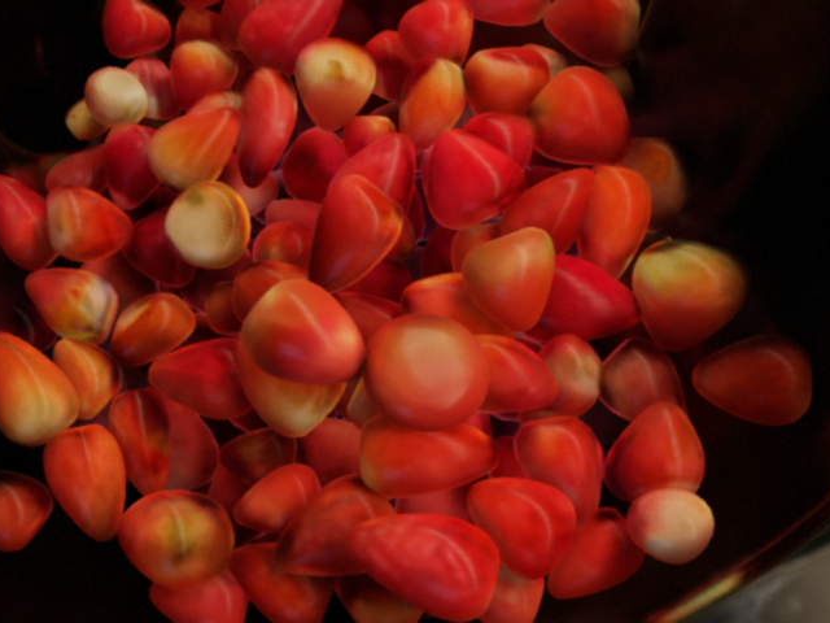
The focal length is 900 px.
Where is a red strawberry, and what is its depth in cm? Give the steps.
Location: (428, 377)
Endpoints: (366, 363), (488, 382)
Size in the image = sqrt((488 - 366)**2 + (382 - 363)**2) = 123 px
Physical size ~ 2.7 cm
Depth = focal length * physical size / size in the image = 900 * 2.7 / 123 = 19.8 cm
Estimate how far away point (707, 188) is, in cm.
26.0
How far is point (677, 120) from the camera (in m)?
0.27
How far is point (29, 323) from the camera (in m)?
0.25
